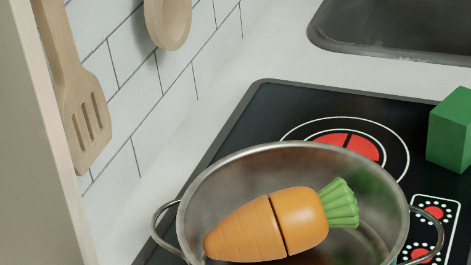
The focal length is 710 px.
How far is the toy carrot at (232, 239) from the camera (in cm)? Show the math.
True size ≈ 4.7 cm
Opposite edges: (203, 249), (279, 224)
Size in the image = √((279 − 203)² + (249 − 224)²) = 80 px
Depth = focal length × true size / size in the image = 710 × 4.7 / 80 = 41.7 cm
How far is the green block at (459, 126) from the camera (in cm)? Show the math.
True size ≈ 5.5 cm
Opposite edges: (452, 171), (466, 87)
Size in the image = √((466 − 452)² + (171 − 87)²) = 85 px
Depth = focal length × true size / size in the image = 710 × 5.5 / 85 = 45.9 cm
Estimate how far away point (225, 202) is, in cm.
42.9
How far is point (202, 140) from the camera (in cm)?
52.5
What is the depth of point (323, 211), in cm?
39.6
